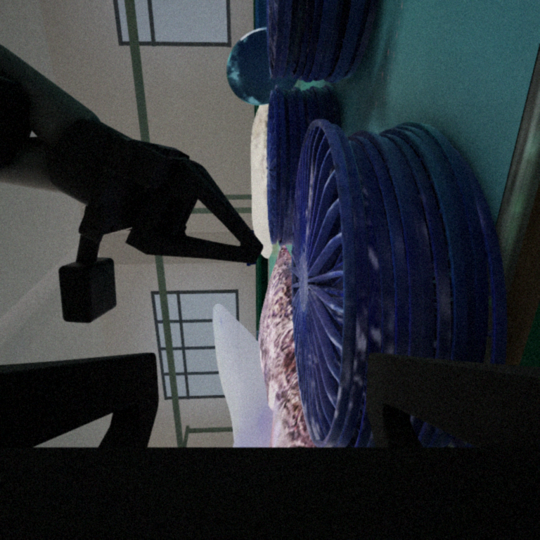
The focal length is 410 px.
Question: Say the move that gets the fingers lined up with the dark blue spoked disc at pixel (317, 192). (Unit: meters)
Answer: 0.020 m to the right, then 0.044 m up.

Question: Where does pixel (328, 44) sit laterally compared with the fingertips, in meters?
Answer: 0.037 m to the right.

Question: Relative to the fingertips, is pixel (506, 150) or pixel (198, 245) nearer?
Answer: Pixel (506, 150).

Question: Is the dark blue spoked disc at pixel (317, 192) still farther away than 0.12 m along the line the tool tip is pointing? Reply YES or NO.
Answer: NO.

